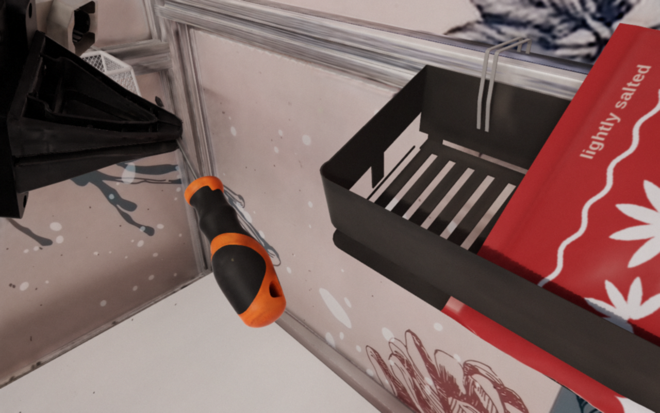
the spot at 91,218 distance from viewpoint	66 centimetres
the spot at 287,186 distance to camera	61 centimetres
depth of the white wire basket located at 103,54	53 centimetres
the spot at 402,0 distance from viewpoint	39 centimetres
the spot at 188,316 vs the spot at 484,194 closest	the spot at 484,194
closer to viewer the spot at 62,17 vs the black basket located at 449,116	the spot at 62,17
